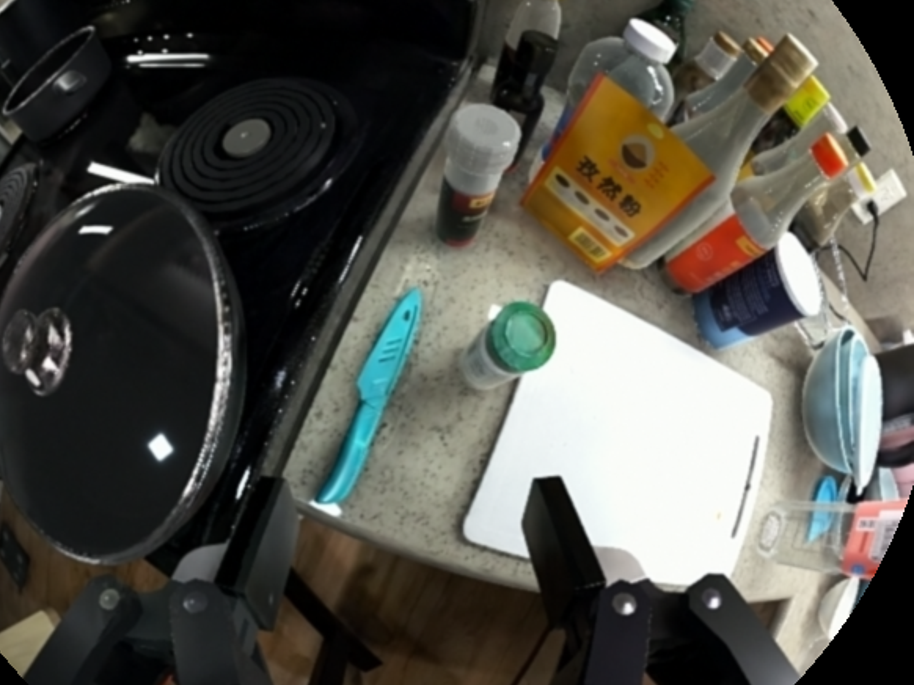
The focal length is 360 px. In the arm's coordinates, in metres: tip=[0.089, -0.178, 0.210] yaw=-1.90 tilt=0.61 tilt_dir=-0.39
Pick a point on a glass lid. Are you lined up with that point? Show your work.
Glass lid: at (148, 326)
Going straight down, the gripper lands at: (400, 448)
Gap right in the image ≈ -0.141 m
Gap up in the image ≈ 0.062 m
Image right, in the arm's axes = (cos(yaw), sin(yaw)) = (cos(-1.90), sin(-1.90)) = (-0.323, -0.946)
Image up, in the arm's axes = (-sin(yaw), cos(yaw)) = (0.946, -0.323)
Move = gap right · image right + gap up · image up = -0.141 · (-0.323, -0.946) + 0.062 · (0.946, -0.323) = (0.104, 0.113) m
Goal = tip + move = (0.089, -0.178) + (0.104, 0.113) = (0.193, -0.065) m
Distance to move = √(0.104² + 0.113²) = 0.154 m
Lined up (within 0.02 m)? 0.154 ≥ 0.02, so no
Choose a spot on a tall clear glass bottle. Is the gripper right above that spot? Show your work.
Tall clear glass bottle: at (726, 126)
Going straight down, the gripper lands at: (400, 448)
Gap right in the image ≈ 0.232 m
Gap up in the image ≈ 0.204 m
Image right, in the arm's axes = (cos(yaw), sin(yaw)) = (cos(-1.90), sin(-1.90)) = (-0.323, -0.946)
Image up, in the arm's axes = (-sin(yaw), cos(yaw)) = (0.946, -0.323)
Move = gap right · image right + gap up · image up = 0.232 · (-0.323, -0.946) + 0.204 · (0.946, -0.323) = (0.118, -0.285) m
Goal = tip + move = (0.089, -0.178) + (0.118, -0.285) = (0.207, -0.463) m
Distance to move = √(0.118² + (-0.285)²) = 0.308 m
Lined up (within 0.02 m)? 0.308 ≥ 0.02, so no
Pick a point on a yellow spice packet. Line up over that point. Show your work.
Yellow spice packet: at (597, 165)
Going straight down, the gripper lands at: (400, 448)
Gap right in the image ≈ 0.158 m
Gap up in the image ≈ 0.215 m
Image right, in the arm's axes = (cos(yaw), sin(yaw)) = (cos(-1.90), sin(-1.90)) = (-0.323, -0.946)
Image up, in the arm's axes = (-sin(yaw), cos(yaw)) = (0.946, -0.323)
Move = gap right · image right + gap up · image up = 0.158 · (-0.323, -0.946) + 0.215 · (0.946, -0.323) = (0.152, -0.219) m
Goal = tip + move = (0.089, -0.178) + (0.152, -0.219) = (0.241, -0.397) m
Distance to move = √(0.152² + (-0.219)²) = 0.267 m
Already lined up (within 0.02 m)? 0.267 ≥ 0.02, so no
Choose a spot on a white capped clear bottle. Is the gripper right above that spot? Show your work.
White capped clear bottle: at (647, 77)
Going straight down, the gripper lands at: (400, 448)
Gap right in the image ≈ 0.172 m
Gap up in the image ≈ 0.241 m
Image right, in the arm's axes = (cos(yaw), sin(yaw)) = (cos(-1.90), sin(-1.90)) = (-0.323, -0.946)
Image up, in the arm's axes = (-sin(yaw), cos(yaw)) = (0.946, -0.323)
Move = gap right · image right + gap up · image up = 0.172 · (-0.323, -0.946) + 0.241 · (0.946, -0.323) = (0.172, -0.241) m
Goal = tip + move = (0.089, -0.178) + (0.172, -0.241) = (0.261, -0.419) m
Distance to move = √(0.172² + (-0.241)²) = 0.296 m
Lined up (within 0.02 m)? 0.296 ≥ 0.02, so no
